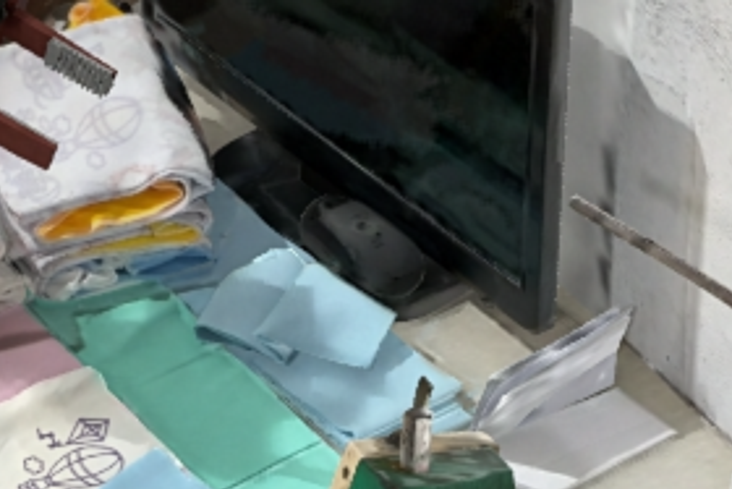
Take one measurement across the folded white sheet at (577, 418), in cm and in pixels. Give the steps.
Physical size ≈ 8.5 cm
Edges: (540, 350), (606, 472)
Size in the image = √((606 − 540)² + (472 − 350)²) = 139 px
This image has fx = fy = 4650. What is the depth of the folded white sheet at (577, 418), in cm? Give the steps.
Depth = focal length × physical size / size in the image = 4650 × 8.5 / 139 = 284.4 cm
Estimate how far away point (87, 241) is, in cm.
289.4
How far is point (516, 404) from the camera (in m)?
2.80
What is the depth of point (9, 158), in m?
2.91
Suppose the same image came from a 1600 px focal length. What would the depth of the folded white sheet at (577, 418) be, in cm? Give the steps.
Depth = focal length × physical size / size in the image = 1600 × 8.5 / 139 = 97.8 cm
